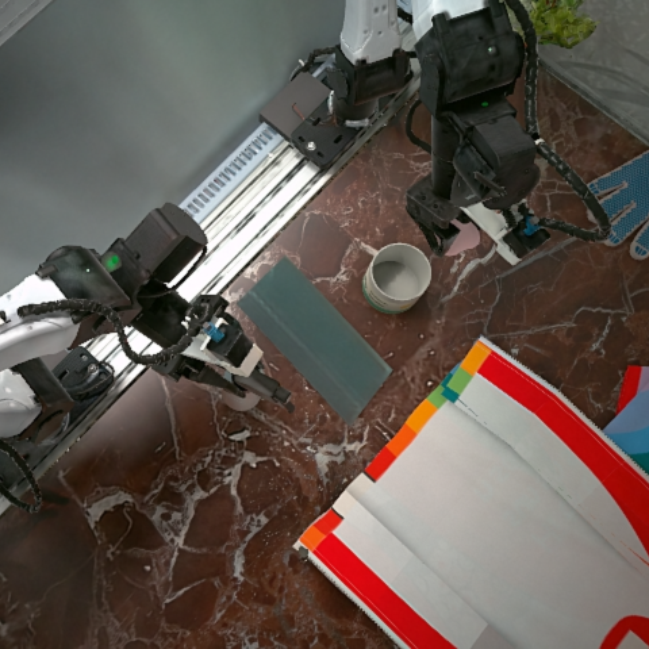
### Next: overall length of the dark rectangular board. Give it in cm. No need to be exact. Spell it out.
twenty-two centimetres

### Can you estimate how wide the dark rectangular board actually is? Give it in cm. No need to be exact. Spell it out.
ten centimetres

